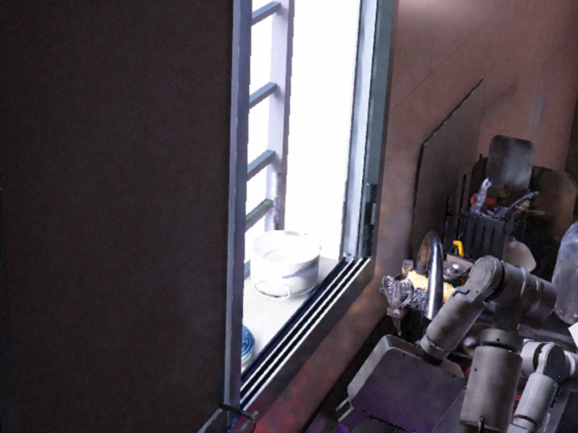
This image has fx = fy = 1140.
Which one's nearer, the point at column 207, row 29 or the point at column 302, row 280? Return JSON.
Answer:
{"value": "point at column 207, row 29"}
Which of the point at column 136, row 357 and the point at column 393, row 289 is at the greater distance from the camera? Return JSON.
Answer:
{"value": "point at column 393, row 289"}
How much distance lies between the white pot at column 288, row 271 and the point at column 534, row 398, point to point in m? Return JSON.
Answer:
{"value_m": 0.70}
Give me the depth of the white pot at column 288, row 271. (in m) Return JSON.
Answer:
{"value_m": 2.57}
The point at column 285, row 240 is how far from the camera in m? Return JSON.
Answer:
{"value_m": 2.71}
